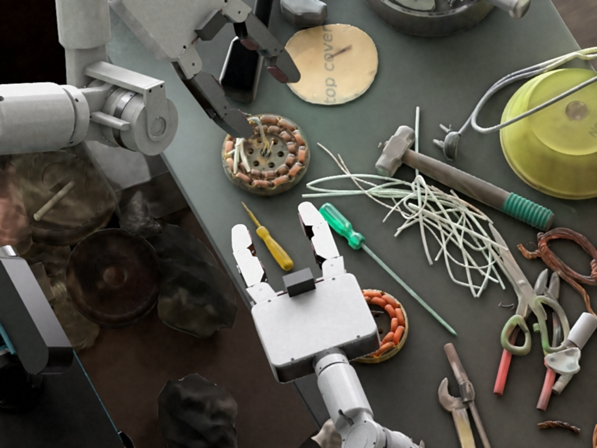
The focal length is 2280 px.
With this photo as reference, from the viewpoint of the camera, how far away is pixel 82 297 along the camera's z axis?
4159 mm

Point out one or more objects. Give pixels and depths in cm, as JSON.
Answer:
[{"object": "large open end spanner", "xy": [464, 426], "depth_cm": 327.1}, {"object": "large green screwdriver", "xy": [329, 215], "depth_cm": 341.0}, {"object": "motor stator", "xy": [236, 167], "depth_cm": 344.1}, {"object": "round beige disc", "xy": [345, 63], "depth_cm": 354.2}]

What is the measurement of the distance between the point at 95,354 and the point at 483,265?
104.2 cm

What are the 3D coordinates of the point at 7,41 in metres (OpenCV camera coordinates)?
(-0.517, -0.325, 4.053)

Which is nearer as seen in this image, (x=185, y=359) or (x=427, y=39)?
(x=427, y=39)

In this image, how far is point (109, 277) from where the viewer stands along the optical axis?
4191mm

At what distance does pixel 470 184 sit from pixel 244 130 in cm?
35.8

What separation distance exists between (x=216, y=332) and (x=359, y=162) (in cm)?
81.3

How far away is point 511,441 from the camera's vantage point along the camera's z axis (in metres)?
3.264

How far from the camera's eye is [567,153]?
3.347 m

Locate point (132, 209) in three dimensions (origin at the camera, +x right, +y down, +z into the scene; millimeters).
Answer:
(-305, -27, 4194)

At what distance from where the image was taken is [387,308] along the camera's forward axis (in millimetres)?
3332

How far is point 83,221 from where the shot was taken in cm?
421.7

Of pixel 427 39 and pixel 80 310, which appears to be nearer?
pixel 427 39

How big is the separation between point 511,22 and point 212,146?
0.508m

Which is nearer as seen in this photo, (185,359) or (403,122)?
(403,122)

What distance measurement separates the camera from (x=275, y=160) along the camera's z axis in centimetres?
345.5

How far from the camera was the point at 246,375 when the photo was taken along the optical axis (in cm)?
414.9
